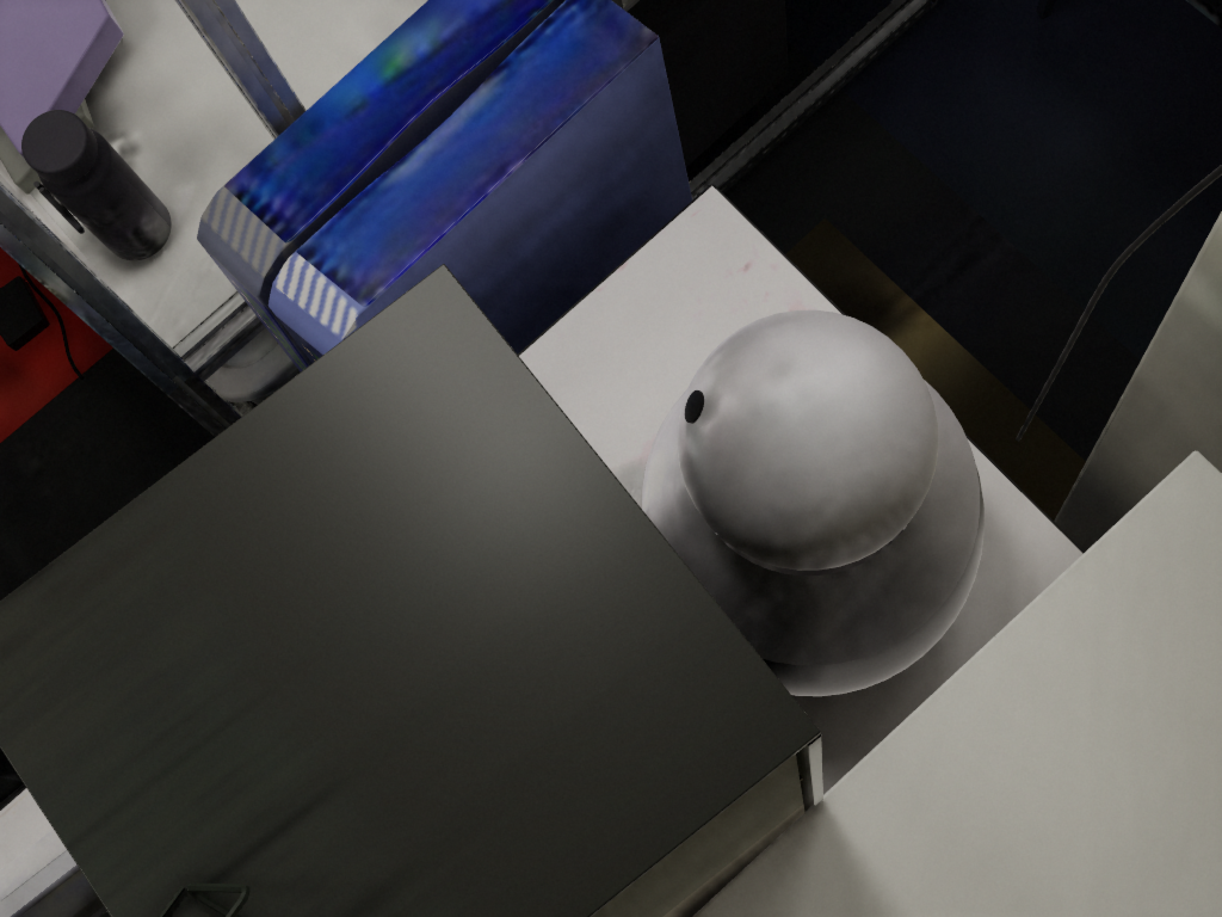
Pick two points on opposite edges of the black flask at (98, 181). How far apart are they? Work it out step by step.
Physical size ≈ 8.5 cm
Endpoints: (64, 217), (122, 158)
Size in the image = √((122 - 64)² + (217 - 158)²) = 83 px
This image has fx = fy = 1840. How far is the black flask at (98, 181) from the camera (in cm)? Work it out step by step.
Distance = focal length · physical size / size in the image = 1840 · 8.5 / 83 = 188.4 cm
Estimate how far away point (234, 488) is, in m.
0.867
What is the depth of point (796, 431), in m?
1.245
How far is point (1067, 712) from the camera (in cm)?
120.6
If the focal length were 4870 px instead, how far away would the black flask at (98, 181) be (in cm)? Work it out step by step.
Distance = focal length · physical size / size in the image = 4870 · 8.5 / 83 = 498.7 cm
